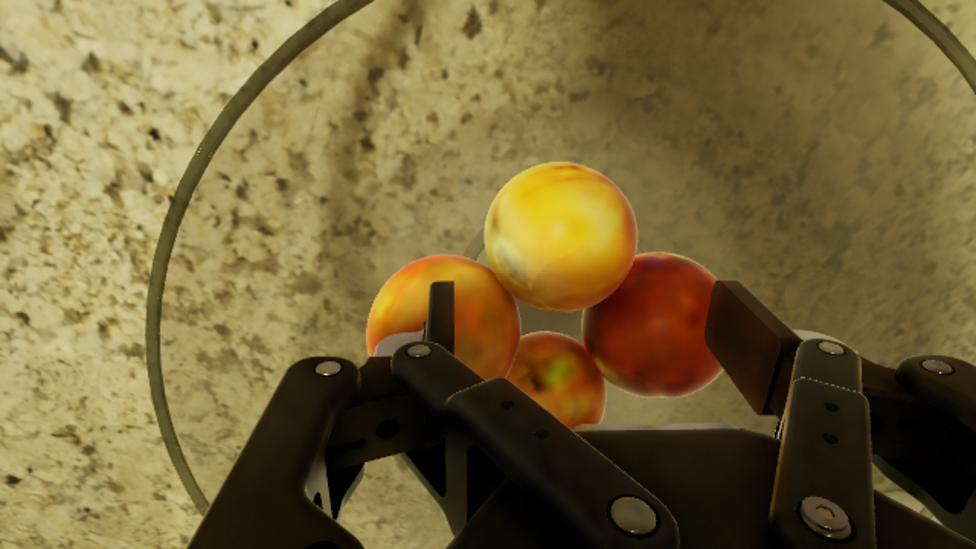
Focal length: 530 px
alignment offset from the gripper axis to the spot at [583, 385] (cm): 1.4 to the right; 6.1 down
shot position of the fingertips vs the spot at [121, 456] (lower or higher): higher
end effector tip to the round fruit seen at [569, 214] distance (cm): 3.4
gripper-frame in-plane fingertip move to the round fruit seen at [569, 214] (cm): 0.2 to the right; 1.9 up
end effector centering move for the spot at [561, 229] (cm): 0.1 to the left; 1.4 up
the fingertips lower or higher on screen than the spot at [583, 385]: higher
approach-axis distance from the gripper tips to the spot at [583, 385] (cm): 4.0
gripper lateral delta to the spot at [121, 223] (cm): 20.3 to the left
